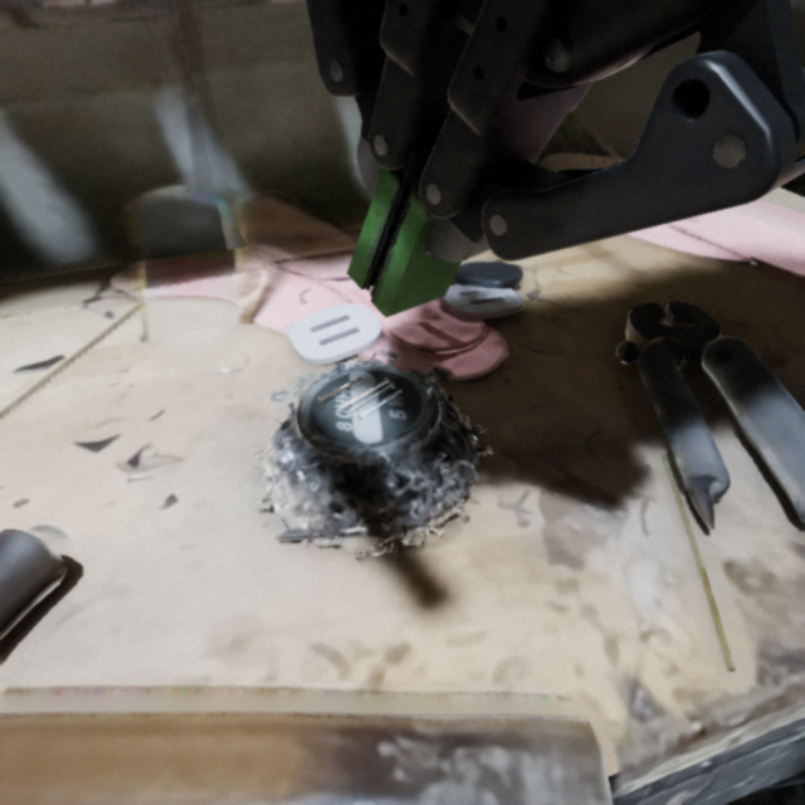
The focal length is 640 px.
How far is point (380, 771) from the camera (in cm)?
14.4
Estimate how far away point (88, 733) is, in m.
0.15
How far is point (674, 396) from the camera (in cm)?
26.4
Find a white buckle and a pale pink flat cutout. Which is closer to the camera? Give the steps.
White buckle: at (315, 332), depth ~ 33.2 cm
Pale pink flat cutout: at (293, 302), depth ~ 36.9 cm
Compare the depths: 33.2 < 36.9
Closer to the camera: white buckle
